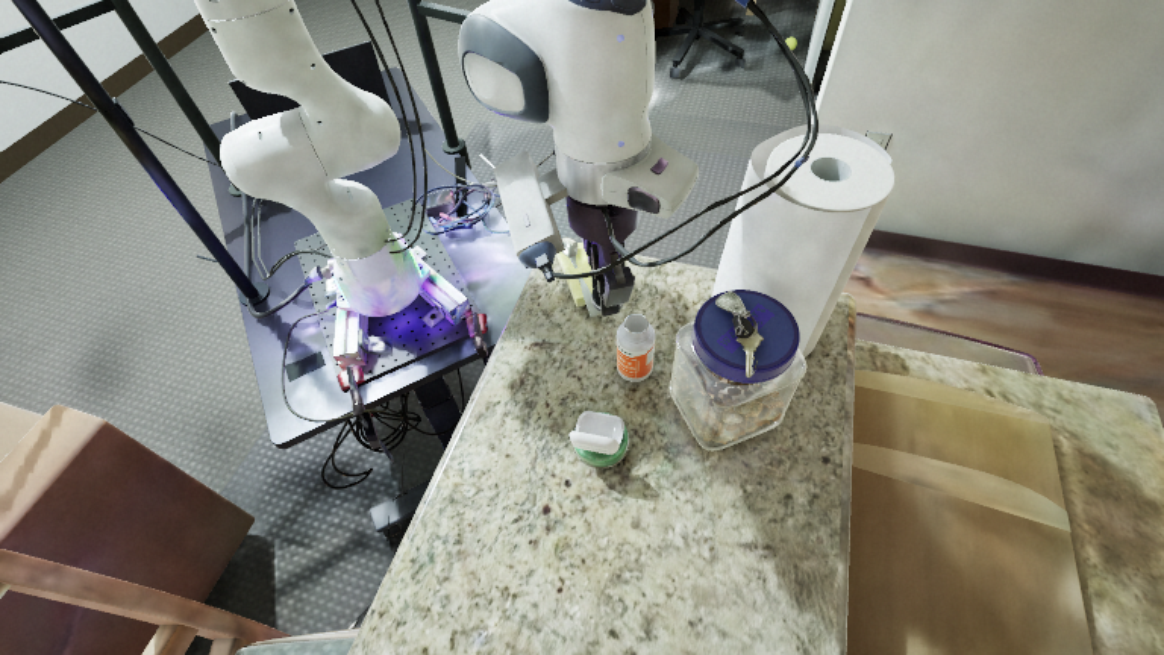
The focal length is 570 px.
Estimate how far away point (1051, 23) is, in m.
1.489
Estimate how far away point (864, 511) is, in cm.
76.3
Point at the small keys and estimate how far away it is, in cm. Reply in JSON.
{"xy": [744, 337], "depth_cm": 60.9}
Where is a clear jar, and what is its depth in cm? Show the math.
Location: (729, 402)
Opposite edges: (671, 377), (786, 408)
Span in pixels = sqrt((786 - 671)^2 + (408 - 377)^2) = 119 px
Actual span: about 14.2 cm
Depth = focal length * actual span / span in pixels = 570 * 14.2 / 119 = 68.0 cm
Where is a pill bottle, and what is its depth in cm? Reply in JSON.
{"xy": [629, 341], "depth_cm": 72.8}
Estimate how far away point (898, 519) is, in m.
0.755
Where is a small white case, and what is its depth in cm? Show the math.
Location: (605, 438)
Opposite edges: (576, 428), (622, 437)
Span in pixels = sqrt((622 - 576)^2 + (437 - 428)^2) = 47 px
Actual span: about 6.0 cm
Depth = focal length * actual span / span in pixels = 570 * 6.0 / 47 = 72.8 cm
